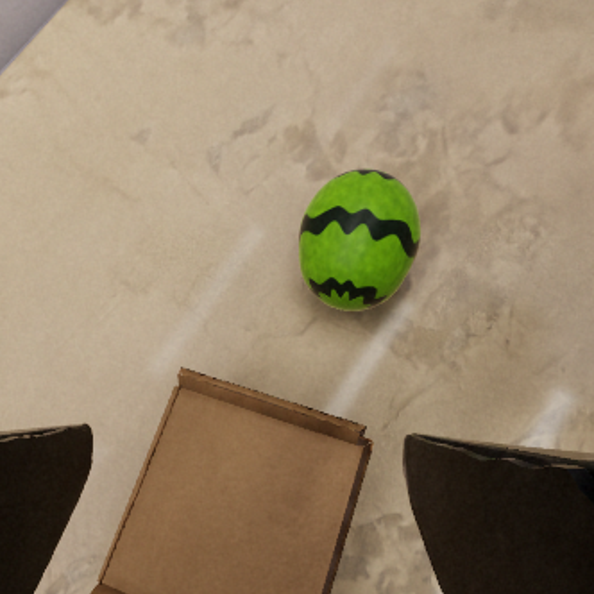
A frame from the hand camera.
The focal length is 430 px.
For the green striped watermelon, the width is 3 in.
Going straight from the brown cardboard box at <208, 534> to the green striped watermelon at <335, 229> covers 7 in.
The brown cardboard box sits 8 in from the camera.
